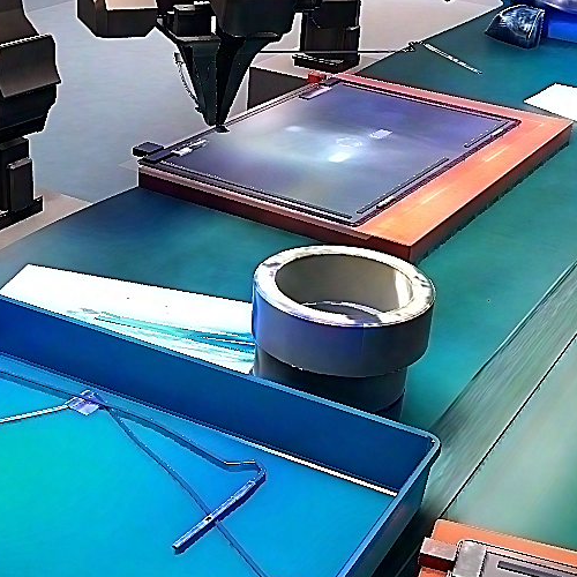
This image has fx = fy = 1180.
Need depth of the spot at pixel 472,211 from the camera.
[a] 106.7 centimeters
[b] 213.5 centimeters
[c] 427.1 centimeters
a
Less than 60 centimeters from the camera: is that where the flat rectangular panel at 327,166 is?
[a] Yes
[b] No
b
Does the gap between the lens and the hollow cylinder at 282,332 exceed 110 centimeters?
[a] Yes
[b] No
b
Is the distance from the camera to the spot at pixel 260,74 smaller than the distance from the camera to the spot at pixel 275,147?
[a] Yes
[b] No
b
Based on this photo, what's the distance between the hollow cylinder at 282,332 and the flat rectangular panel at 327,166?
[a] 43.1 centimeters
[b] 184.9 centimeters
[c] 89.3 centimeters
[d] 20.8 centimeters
a
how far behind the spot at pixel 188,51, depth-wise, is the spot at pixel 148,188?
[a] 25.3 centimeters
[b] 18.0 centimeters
a
